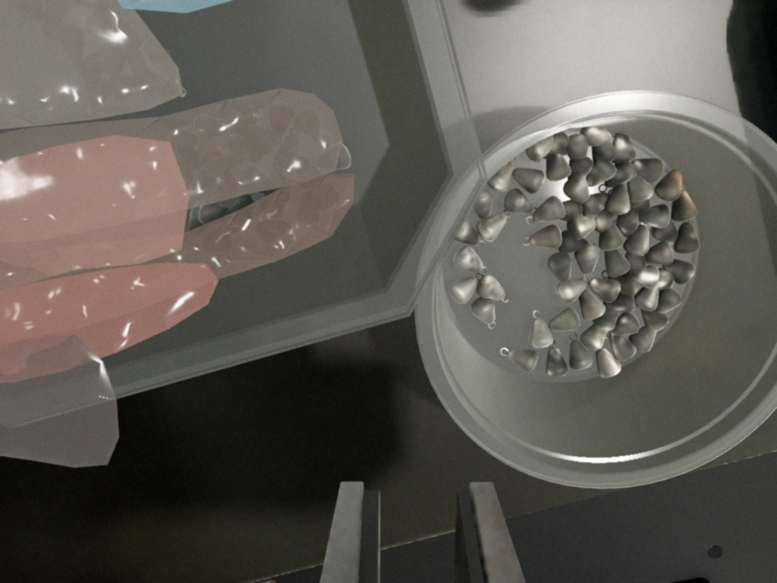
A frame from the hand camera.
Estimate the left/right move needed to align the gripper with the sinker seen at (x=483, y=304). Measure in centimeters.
Right by 3.0 cm.
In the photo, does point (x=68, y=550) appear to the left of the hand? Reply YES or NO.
YES.
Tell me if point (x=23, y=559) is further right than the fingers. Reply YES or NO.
NO.
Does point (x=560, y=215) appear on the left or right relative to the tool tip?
Right.
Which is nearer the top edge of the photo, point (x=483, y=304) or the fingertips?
Point (x=483, y=304).
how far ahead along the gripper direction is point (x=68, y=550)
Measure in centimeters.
12.7 cm.
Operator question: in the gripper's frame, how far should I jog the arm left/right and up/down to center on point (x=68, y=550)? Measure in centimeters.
Left by 14.3 cm and down by 12.1 cm.
